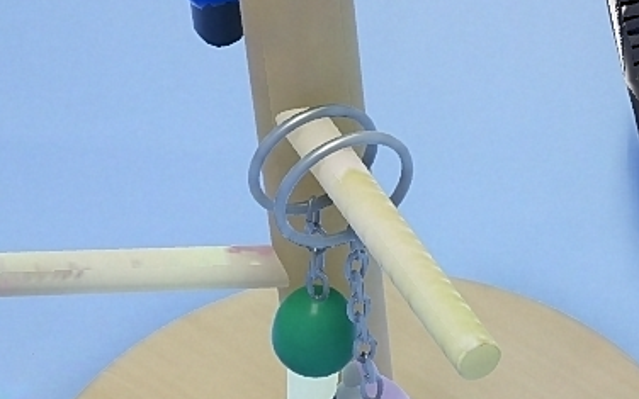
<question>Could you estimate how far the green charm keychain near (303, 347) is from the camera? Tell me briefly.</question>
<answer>The green charm keychain near (303, 347) sits about 30.0 inches away.</answer>
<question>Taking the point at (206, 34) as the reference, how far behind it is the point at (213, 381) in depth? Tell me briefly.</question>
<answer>5.4 inches more distance.</answer>
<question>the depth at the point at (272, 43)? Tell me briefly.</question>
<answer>That's 28.5 inches.</answer>
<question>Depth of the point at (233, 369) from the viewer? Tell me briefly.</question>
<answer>Somewhere near 34.6 inches.</answer>
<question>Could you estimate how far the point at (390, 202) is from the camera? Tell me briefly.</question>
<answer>Its depth is about 28.1 inches.</answer>
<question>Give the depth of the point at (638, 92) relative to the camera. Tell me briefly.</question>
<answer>33.5 inches or so.</answer>
